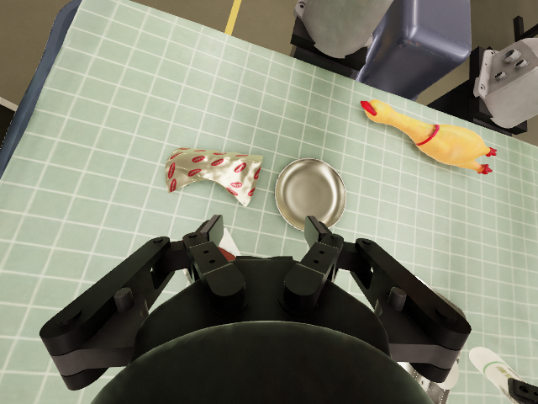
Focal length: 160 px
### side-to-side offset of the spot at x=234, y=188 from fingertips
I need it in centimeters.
left by 5.0

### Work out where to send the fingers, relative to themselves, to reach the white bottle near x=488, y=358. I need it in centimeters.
right by 31.6, down by 21.3, forward by 0.6

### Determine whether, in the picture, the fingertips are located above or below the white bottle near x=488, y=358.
above

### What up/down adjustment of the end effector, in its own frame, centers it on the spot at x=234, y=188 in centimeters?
up by 0.8

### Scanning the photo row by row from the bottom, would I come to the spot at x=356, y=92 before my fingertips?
no

